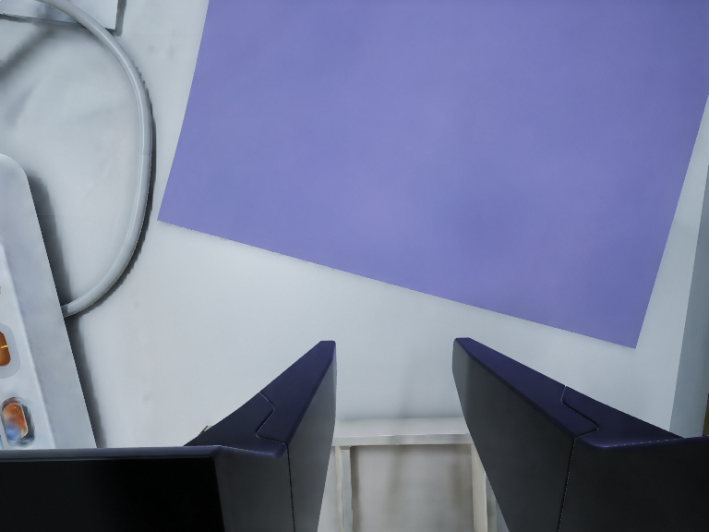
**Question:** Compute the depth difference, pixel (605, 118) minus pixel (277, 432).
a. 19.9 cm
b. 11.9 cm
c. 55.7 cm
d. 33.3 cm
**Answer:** a

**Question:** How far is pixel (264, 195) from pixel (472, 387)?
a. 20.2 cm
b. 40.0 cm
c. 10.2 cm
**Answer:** a

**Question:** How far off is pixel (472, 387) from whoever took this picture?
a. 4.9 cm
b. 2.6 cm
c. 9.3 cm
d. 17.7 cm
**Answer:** c

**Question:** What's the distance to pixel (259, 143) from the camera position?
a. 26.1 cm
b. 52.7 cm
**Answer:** a

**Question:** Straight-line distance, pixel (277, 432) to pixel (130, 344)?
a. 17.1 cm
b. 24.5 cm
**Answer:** b

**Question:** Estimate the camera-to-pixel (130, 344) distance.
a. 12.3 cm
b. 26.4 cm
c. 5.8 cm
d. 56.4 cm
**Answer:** b

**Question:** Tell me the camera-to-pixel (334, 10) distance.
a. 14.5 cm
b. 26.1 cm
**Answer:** b

